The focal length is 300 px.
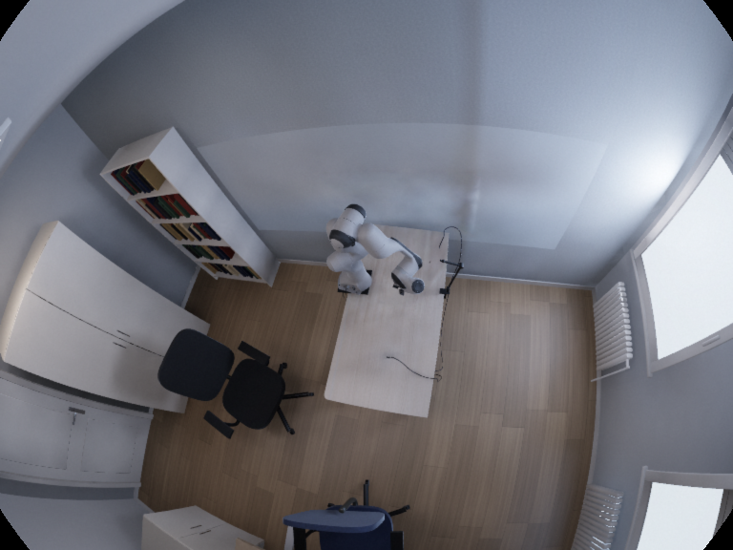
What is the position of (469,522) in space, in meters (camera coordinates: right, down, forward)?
(0.779, 1.881, 1.634)

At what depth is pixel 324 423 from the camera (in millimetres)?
2234

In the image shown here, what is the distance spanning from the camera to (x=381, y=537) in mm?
1364

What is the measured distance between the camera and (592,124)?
1.001 metres

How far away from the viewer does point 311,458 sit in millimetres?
2106

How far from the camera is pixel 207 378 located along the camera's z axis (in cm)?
182.1

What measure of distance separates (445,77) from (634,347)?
2.084 meters

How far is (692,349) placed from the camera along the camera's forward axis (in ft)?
2.796

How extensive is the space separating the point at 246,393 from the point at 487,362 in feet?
6.181

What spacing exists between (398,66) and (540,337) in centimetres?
225.6

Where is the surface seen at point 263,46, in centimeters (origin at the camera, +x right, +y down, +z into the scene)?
(-46.4, -103.4, 102.4)

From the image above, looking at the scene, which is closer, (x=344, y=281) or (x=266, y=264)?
(x=344, y=281)

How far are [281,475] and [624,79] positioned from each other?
3.376 m

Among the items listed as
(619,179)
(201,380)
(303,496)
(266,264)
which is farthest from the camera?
(266,264)

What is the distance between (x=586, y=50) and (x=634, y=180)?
0.859 metres

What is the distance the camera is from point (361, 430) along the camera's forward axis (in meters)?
2.161

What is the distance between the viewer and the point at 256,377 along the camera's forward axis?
202.8 cm

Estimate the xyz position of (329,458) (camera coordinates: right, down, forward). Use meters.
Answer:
(-0.295, 1.476, 2.086)

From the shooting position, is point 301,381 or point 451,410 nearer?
point 451,410

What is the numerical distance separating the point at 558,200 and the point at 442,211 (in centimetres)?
75.7

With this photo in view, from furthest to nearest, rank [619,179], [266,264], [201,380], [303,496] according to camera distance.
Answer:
[266,264] > [303,496] > [201,380] > [619,179]

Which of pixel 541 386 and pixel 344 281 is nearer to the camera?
pixel 344 281

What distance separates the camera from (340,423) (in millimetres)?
2215
